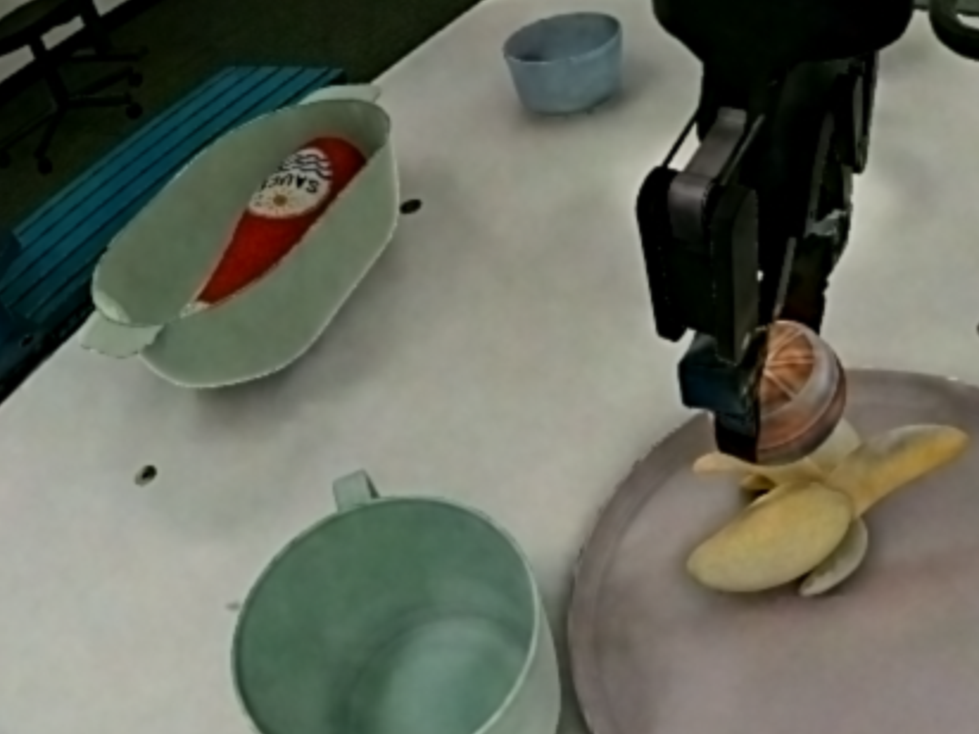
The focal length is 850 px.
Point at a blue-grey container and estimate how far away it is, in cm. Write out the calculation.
Pixel: (573, 72)
Opposite edges: (513, 81), (622, 45)
Apparent size = √((622 - 513)² + (81 - 45)²) = 115 px
True size ≈ 10.2 cm
Depth = focal length · true size / apparent size = 850 · 10.2 / 115 = 75.4 cm
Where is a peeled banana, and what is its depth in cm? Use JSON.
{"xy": [825, 509], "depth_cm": 34.6}
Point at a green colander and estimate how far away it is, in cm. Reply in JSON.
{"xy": [165, 238], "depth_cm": 59.2}
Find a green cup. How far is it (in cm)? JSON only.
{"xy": [464, 692], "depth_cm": 35.4}
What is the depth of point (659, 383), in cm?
48.3
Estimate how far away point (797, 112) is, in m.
0.226
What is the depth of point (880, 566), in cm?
36.0
